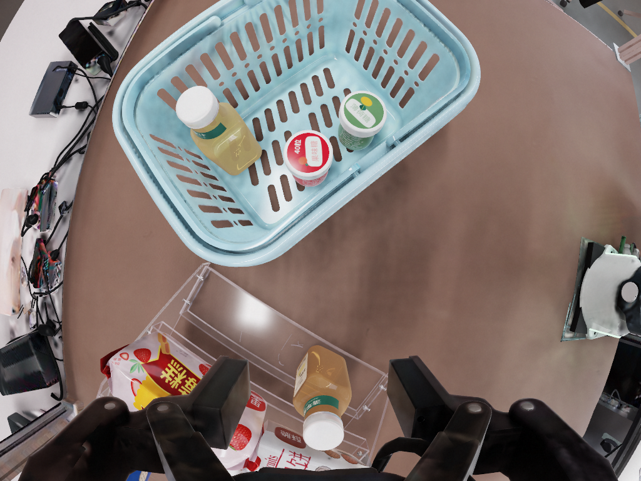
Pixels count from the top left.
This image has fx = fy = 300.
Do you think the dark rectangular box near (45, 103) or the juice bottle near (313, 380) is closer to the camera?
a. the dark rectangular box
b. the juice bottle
b
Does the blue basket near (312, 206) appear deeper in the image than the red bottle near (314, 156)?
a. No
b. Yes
a
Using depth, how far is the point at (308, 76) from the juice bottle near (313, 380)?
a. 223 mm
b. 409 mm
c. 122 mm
b
